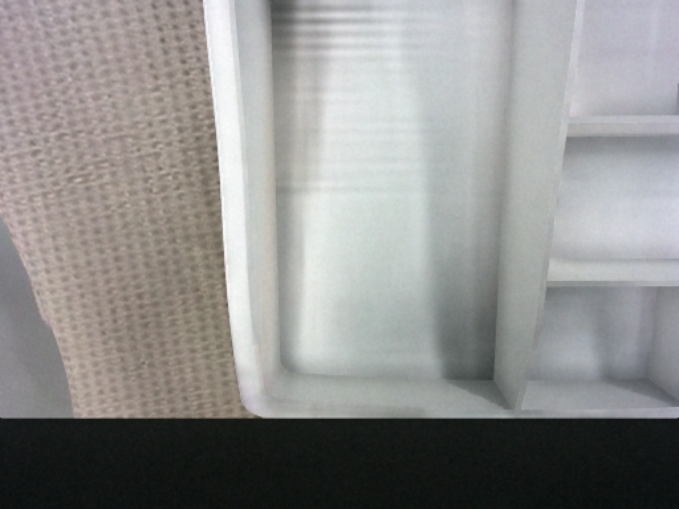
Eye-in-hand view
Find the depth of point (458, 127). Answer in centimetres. 16.4 cm
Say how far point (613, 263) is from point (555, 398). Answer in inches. 2.0 in
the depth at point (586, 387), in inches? 6.8 in
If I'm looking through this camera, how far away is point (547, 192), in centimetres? 13.2 cm
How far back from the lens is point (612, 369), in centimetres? 17.8 cm
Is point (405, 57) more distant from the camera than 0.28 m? no
